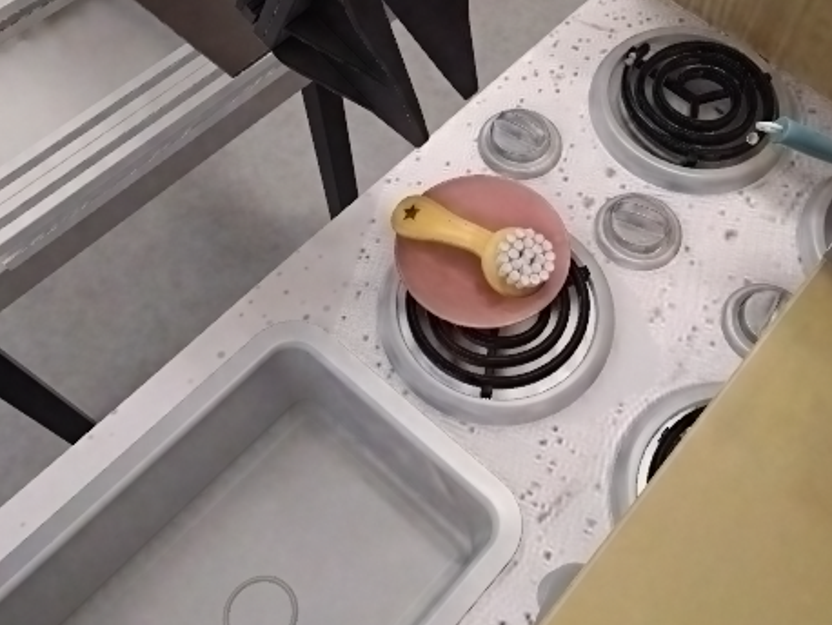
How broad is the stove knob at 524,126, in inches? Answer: 1.4 inches
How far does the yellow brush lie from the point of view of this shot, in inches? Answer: 16.1 inches
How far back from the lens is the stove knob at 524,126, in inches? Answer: 18.9 inches
